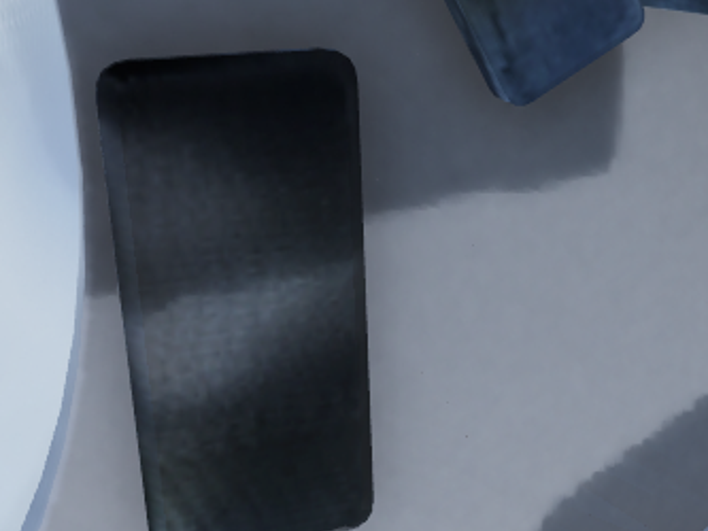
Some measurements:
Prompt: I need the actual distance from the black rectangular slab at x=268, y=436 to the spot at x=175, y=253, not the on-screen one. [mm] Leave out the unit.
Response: 38

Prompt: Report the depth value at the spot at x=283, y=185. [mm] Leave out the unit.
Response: 163

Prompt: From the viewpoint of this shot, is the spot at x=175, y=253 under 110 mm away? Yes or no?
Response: no

